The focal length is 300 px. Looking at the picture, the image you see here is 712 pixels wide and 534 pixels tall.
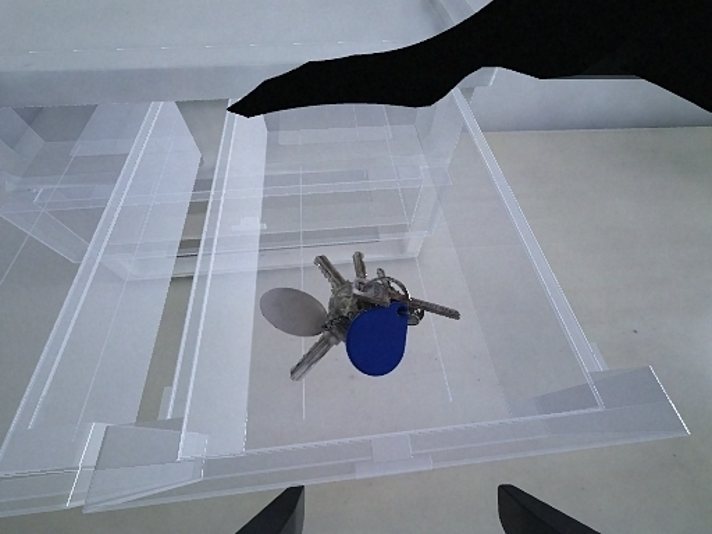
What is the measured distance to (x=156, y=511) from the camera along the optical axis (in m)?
0.244

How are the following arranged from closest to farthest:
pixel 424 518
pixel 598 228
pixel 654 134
1. pixel 424 518
2. pixel 598 228
3. pixel 654 134

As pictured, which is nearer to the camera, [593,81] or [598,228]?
[598,228]

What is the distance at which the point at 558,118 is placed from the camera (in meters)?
0.500

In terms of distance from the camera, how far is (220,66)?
0.507ft

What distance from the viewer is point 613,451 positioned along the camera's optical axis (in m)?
0.271

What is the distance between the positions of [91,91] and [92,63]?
14 mm

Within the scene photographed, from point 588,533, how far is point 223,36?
25.7 centimetres

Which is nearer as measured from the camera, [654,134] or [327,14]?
[327,14]

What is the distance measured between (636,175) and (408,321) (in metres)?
0.531

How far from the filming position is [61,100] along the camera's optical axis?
16.1 cm

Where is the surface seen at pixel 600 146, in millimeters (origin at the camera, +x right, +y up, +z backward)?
(402, 198, -494)

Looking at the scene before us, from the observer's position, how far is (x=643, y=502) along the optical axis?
25.2 cm

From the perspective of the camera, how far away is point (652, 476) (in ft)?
0.858

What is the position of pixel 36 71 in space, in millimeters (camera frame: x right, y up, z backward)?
(-158, 97, -148)

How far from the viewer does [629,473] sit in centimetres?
26.2

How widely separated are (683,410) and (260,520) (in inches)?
16.14
